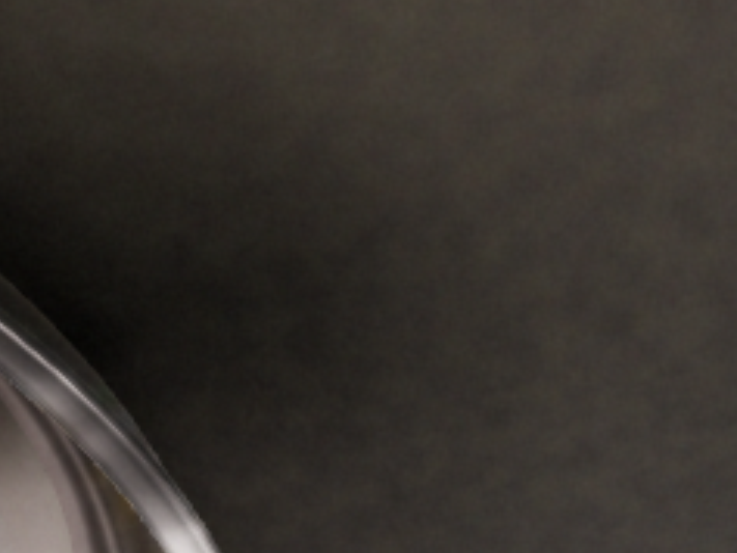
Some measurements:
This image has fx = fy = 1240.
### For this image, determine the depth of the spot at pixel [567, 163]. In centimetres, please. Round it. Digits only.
18

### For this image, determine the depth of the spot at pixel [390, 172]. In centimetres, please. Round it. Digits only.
18

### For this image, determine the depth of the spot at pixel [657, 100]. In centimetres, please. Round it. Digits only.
17

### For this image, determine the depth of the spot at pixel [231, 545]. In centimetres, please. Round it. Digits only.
22

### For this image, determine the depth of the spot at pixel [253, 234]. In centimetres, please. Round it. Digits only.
18

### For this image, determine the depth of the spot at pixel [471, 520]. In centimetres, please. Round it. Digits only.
22

